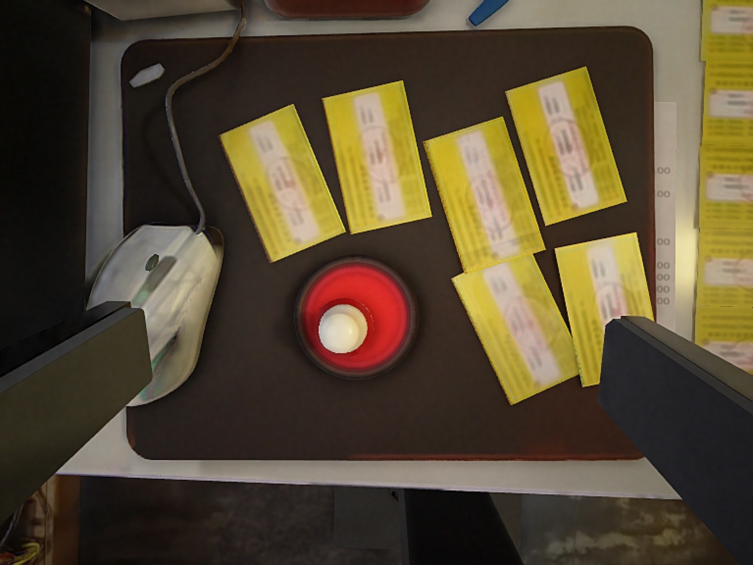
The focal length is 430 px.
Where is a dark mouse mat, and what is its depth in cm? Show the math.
Location: (244, 373)
Endpoints: (391, 32), (391, 460)
Size in the image = 460 - 32 = 428 px
Real size ≈ 28.0 cm
Distance from the camera = focal length · real size / size in the image = 430 · 28.0 / 428 = 28.1 cm
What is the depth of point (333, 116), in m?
0.279
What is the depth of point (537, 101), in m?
0.276
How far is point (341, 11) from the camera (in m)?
0.273
